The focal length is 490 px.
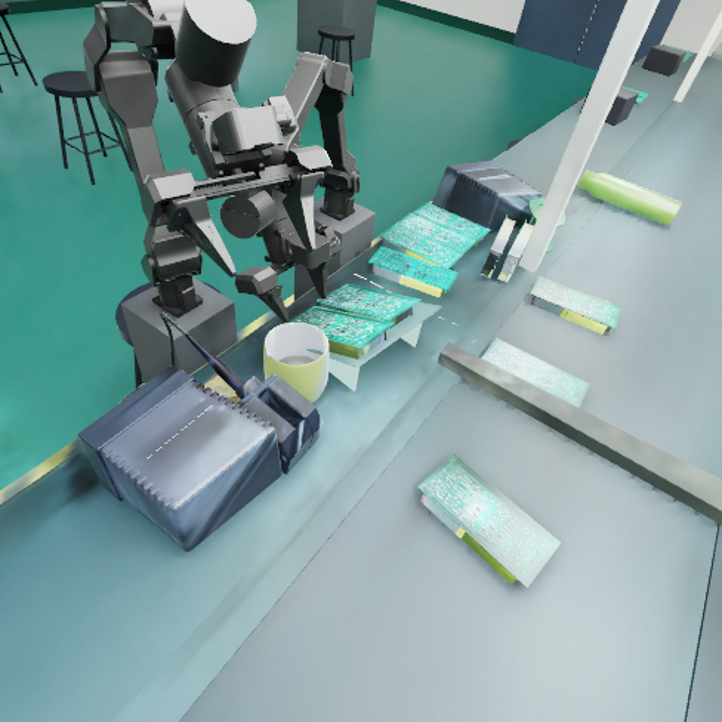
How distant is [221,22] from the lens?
394 millimetres

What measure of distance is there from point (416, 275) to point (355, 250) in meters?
0.275

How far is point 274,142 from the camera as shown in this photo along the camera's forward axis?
0.429m

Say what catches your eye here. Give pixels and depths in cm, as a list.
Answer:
- soldering iron stand (272,398): 67.3 cm
- green circuit board (518,540): 63.0 cm
- soldering station (209,440): 57.7 cm
- brown metal bar (576,422): 77.3 cm

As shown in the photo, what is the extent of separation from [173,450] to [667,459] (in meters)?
0.706

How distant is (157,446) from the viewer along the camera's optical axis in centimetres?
56.4

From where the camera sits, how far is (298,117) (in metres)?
0.707

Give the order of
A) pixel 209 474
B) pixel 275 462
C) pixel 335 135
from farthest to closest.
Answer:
1. pixel 335 135
2. pixel 275 462
3. pixel 209 474

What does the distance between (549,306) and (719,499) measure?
1.496ft

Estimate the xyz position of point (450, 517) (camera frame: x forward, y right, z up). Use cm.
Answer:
(64.2, 11.7, -20.5)

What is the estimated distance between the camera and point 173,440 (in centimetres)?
57.2

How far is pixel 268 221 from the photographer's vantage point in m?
0.681

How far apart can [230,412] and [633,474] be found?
0.605 m

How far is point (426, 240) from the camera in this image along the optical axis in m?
1.105

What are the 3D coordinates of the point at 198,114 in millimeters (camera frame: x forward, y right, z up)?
(451, -149, 226)

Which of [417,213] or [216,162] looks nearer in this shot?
[216,162]

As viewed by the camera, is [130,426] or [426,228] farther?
[426,228]

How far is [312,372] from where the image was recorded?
2.311ft
